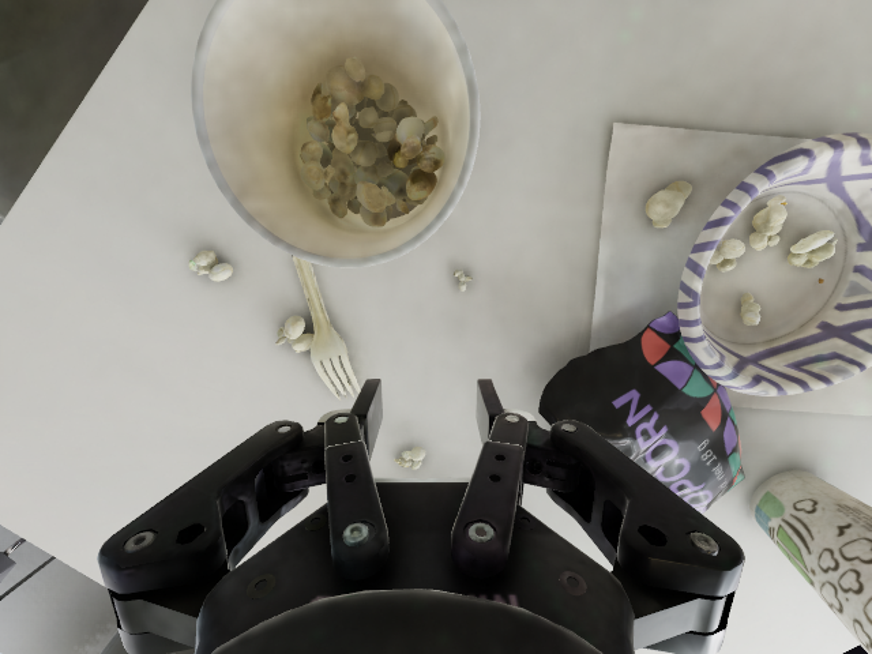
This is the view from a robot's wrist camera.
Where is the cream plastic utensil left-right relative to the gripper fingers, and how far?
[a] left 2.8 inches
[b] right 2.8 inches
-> [a]
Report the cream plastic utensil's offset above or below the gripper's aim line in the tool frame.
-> up 0.3 inches
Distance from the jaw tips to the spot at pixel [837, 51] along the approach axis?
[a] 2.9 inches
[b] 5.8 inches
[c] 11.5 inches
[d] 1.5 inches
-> [a]
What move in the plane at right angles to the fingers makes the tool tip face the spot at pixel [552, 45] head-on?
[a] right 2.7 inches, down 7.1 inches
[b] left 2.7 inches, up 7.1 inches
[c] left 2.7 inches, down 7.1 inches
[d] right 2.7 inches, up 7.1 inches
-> [d]
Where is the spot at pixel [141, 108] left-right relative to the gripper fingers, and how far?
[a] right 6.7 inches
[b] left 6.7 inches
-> [b]
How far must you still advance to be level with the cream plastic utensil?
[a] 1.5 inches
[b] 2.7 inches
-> [b]
